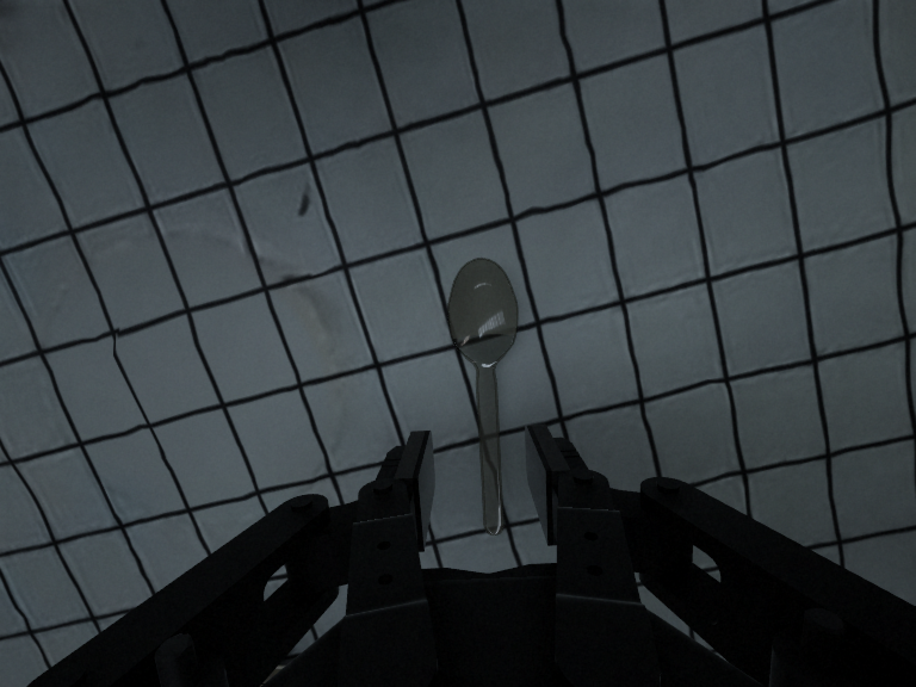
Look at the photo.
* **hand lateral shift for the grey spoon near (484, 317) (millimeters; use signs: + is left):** -4
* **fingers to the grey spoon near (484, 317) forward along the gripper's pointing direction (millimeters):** 55
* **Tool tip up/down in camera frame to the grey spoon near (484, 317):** up
